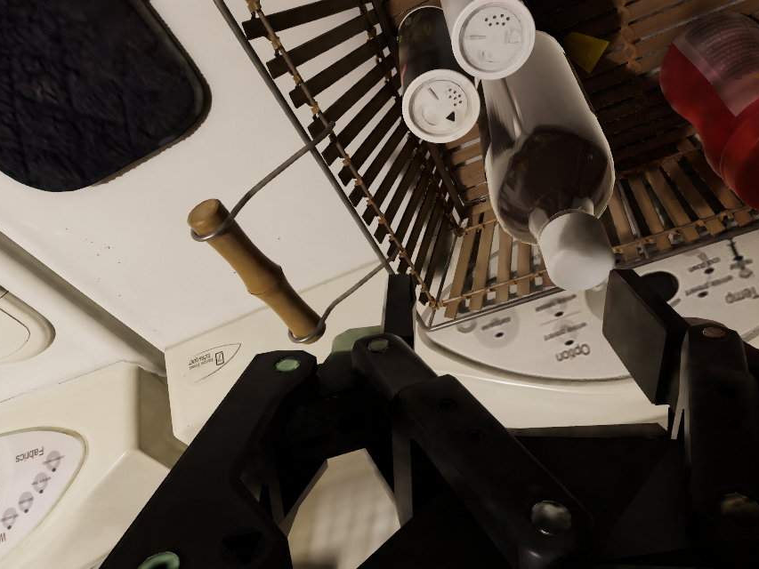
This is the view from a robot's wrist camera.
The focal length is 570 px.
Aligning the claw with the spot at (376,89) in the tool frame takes 0.046m to the left and 0.033m up.
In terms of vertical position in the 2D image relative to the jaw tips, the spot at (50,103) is further up.
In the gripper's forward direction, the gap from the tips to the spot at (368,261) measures 0.309m.
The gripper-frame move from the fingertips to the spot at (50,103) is 0.248m to the left, 0.029m up and 0.239m forward.
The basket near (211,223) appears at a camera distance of 0.279m.
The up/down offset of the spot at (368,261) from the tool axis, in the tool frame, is 0.114m down.
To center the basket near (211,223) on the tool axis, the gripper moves 0.124m to the left and 0.014m down.
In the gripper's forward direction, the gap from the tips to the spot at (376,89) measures 0.260m.
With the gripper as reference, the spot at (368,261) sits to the left.
